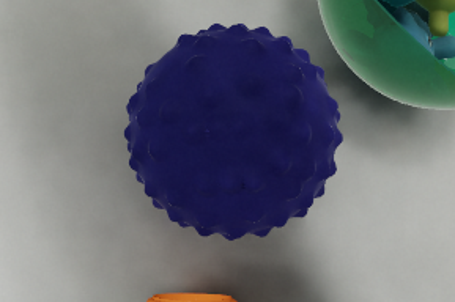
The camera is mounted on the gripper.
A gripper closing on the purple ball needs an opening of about 7.0 centimetres.
